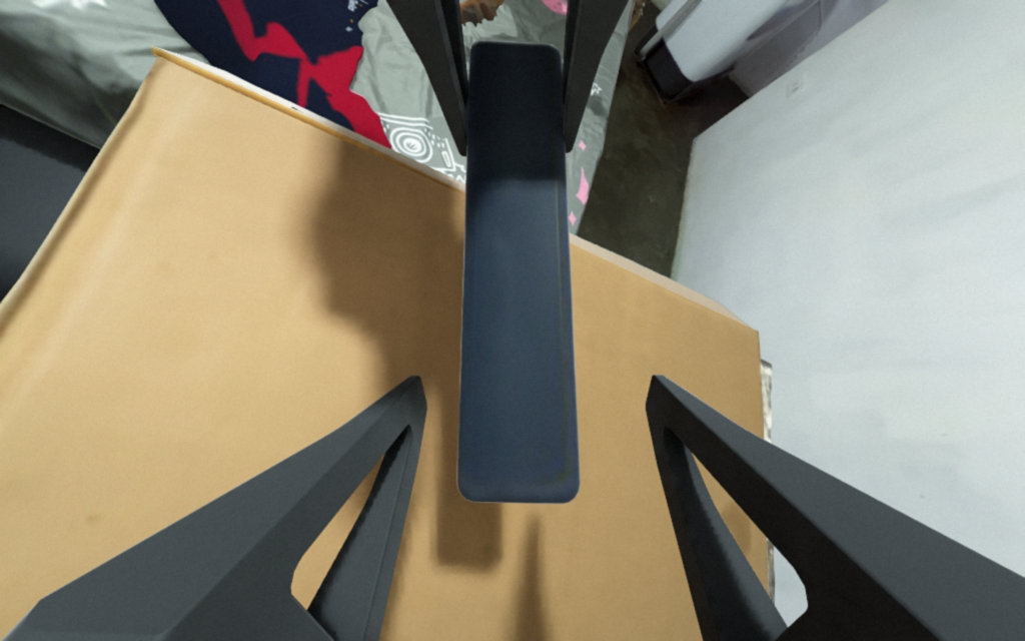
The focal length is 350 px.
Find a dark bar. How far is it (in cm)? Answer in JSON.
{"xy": [523, 437], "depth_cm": 10.4}
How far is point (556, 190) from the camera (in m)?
0.120
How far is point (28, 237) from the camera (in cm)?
58.4
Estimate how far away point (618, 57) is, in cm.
100.6
